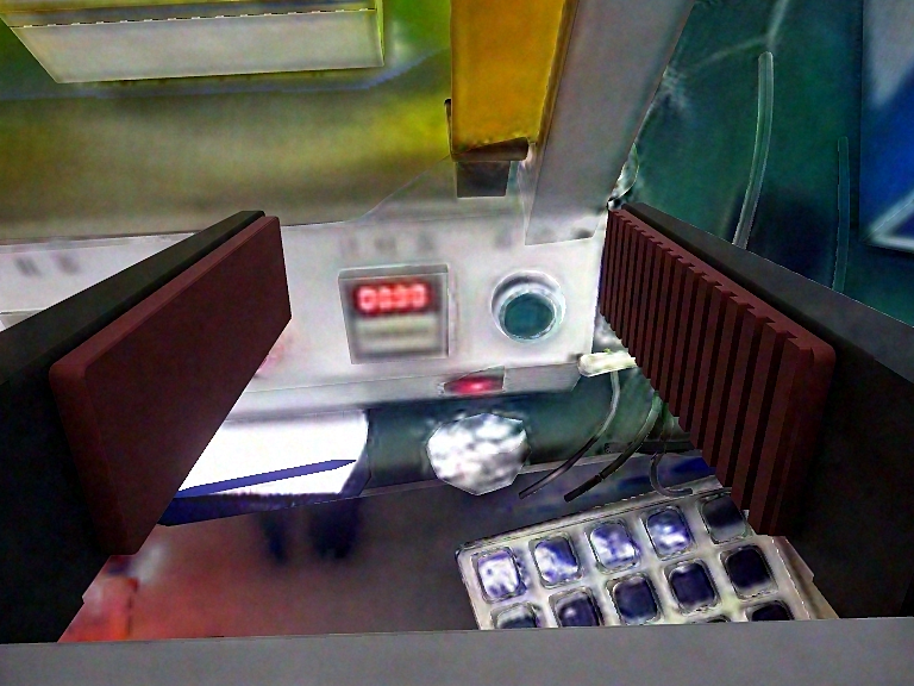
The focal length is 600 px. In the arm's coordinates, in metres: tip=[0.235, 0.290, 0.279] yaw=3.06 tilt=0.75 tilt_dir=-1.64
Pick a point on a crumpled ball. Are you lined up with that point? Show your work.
Crumpled ball: at (483, 438)
Where the gripper would land if it went straight down: (453, 457)
Gap right in the image ≈ 0.018 m
Gap up in the image ≈ 0.011 m
Image right, in the arm's axes = (cos(yaw), sin(yaw)) = (cos(3.06), sin(3.06)) = (-0.997, 0.082)
Image up, in the arm's axes = (-sin(yaw), cos(yaw)) = (-0.082, -0.997)
Move = gap right × image right + gap up × image up = 0.018 × (-0.997, 0.082) + 0.011 × (-0.082, -0.997) = (-0.019, -0.009) m
New position = tip + move = (0.235, 0.290) + (-0.019, -0.009) = (0.216, 0.281) m
Length of the move = √((-0.019)² + (-0.009)²) = 0.021 m
Lined up (within 0.02 m)? 0.021 ≥ 0.02, so no
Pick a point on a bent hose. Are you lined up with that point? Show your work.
Bent hose: at (764, 94)
Where the gripper would land if it went straight down: (453, 457)
Gap right in the image ≈ 0.219 m
Gap up in the image ≈ 0.238 m
Image right, in the arm's axes = (cos(yaw), sin(yaw)) = (cos(3.06), sin(3.06)) = (-0.997, 0.082)
Image up, in the arm's axes = (-sin(yaw), cos(yaw)) = (-0.082, -0.997)
Move = gap right × image right + gap up × image up = 0.219 × (-0.997, 0.082) + 0.238 × (-0.082, -0.997) = (-0.238, -0.219) m
New position = tip + move = (0.235, 0.290) + (-0.238, -0.219) = (-0.003, 0.071) m
Length of the move = √((-0.238)² + (-0.219)²) = 0.323 m
Lined up (within 0.02 m)? 0.323 ≥ 0.02, so no
